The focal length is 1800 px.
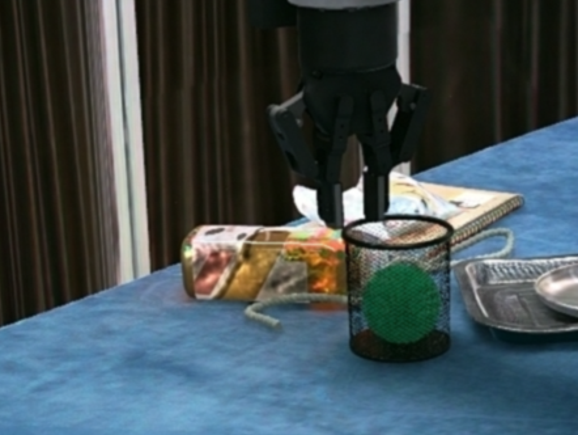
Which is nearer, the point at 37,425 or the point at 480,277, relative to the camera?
the point at 37,425

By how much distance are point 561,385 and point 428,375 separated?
0.103 m

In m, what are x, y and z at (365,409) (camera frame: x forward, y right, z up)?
(1.320, 0.056, -0.141)

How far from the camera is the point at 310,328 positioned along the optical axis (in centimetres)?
149.6

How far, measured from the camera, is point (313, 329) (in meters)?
1.493

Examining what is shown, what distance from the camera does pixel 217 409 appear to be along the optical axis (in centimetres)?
133.1

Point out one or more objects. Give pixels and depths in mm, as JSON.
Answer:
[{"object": "drink bottle", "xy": [271, 254], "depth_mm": 1541}, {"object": "black mesh pen cup", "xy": [394, 354], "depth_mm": 1406}, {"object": "braided cord", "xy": [262, 319], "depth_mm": 1506}]

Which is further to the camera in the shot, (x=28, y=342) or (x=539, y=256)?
(x=539, y=256)

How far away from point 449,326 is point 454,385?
8.2 centimetres

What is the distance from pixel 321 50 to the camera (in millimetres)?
1326

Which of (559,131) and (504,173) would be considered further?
(559,131)

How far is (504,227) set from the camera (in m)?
1.758

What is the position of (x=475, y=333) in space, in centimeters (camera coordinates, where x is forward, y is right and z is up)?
(146.8, 15.2, -9.4)

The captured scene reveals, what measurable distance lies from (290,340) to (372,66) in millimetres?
262

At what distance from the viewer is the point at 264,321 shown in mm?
1503

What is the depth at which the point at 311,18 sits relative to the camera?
4.346 feet

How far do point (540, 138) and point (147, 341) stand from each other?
770 mm

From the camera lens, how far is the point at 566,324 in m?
1.476
